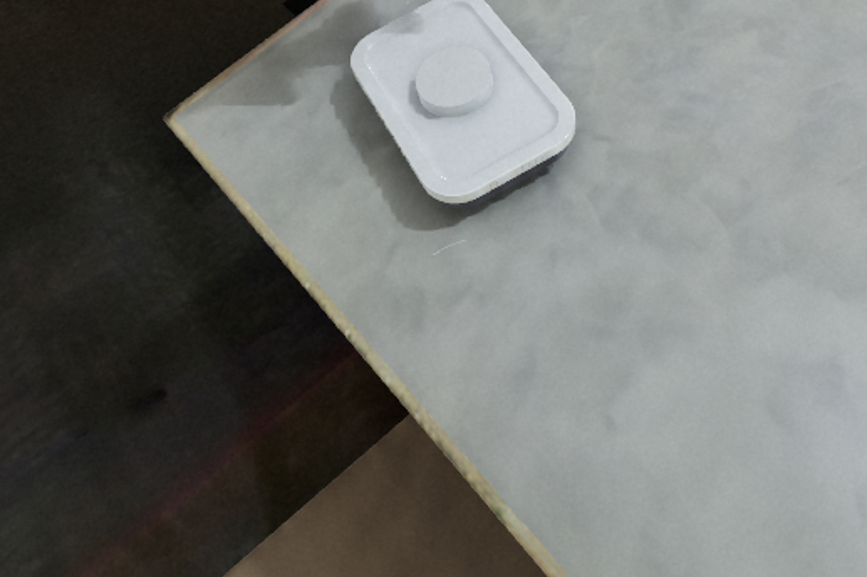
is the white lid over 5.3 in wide Nope.
